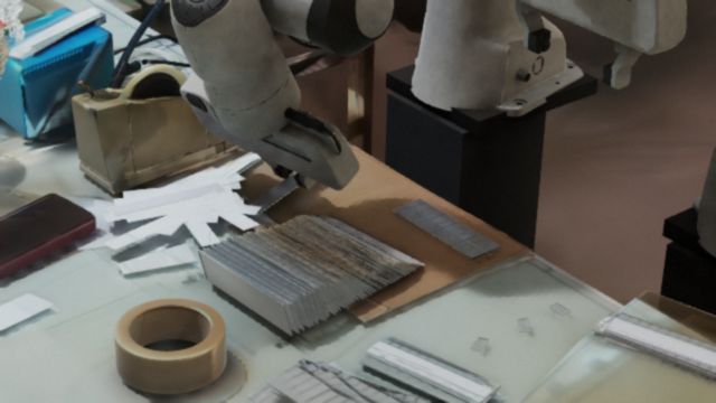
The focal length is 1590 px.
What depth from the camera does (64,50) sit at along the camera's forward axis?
185.9 centimetres

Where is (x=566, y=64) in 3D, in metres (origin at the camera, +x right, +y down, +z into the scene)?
(0.265, -0.174, 2.024)

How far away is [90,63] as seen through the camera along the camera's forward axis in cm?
189.0

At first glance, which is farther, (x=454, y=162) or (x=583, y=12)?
(x=454, y=162)

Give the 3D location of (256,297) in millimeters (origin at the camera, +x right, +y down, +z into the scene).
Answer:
(-96, 91, 1513)

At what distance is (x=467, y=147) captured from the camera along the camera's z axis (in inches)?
75.06

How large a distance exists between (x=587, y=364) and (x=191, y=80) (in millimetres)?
519

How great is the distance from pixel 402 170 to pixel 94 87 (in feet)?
1.303

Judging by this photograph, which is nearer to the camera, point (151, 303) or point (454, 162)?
point (151, 303)

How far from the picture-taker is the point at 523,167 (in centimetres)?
199.0

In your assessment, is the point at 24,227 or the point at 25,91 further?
the point at 25,91

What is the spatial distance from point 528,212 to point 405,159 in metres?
0.175

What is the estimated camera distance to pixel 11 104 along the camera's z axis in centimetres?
186.0

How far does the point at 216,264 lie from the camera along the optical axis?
5.068 feet

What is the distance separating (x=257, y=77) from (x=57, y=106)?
0.395 metres

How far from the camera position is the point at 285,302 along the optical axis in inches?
58.45

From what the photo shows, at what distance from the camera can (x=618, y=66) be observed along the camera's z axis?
4.218 feet
